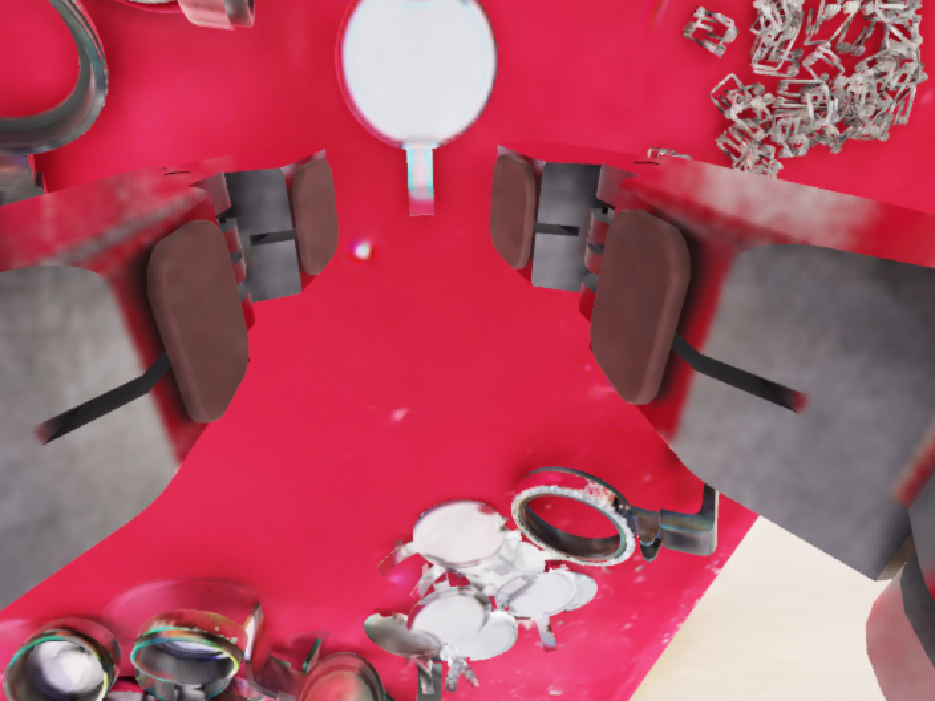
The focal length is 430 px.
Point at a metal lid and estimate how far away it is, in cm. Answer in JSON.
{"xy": [429, 622], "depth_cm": 30.0}
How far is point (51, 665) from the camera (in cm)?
31.0
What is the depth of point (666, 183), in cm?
7.2
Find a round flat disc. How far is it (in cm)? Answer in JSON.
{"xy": [411, 86], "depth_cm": 16.5}
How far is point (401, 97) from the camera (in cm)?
16.6
